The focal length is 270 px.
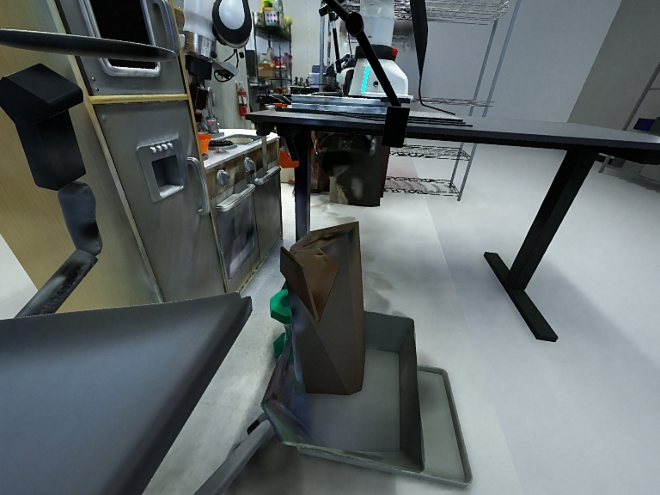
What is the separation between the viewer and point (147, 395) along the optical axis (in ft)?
0.918

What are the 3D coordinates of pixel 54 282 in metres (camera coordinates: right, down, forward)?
(-0.446, 0.056, 0.432)

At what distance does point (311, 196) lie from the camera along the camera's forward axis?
7.316 ft

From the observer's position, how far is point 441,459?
65.8 cm

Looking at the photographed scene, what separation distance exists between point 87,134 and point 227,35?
46.5cm

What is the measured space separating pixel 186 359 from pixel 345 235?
33.0 centimetres

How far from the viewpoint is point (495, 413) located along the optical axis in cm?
76.4

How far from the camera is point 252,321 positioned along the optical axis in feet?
3.346

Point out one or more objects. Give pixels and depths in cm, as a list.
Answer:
- oven door [231, 241]: 99.8 cm

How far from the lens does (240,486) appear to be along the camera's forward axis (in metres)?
0.600

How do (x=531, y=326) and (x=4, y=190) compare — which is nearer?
(x=4, y=190)

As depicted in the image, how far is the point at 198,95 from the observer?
0.794 metres

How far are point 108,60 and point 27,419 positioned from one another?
55.1 cm

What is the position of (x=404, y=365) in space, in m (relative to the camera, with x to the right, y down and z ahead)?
(0.189, 0.300, 0.677)

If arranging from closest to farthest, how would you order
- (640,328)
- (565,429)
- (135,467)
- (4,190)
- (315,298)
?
1. (135,467)
2. (315,298)
3. (4,190)
4. (565,429)
5. (640,328)

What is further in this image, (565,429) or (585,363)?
(585,363)

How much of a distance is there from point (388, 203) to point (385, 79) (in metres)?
1.587

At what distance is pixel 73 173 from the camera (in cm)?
40.1
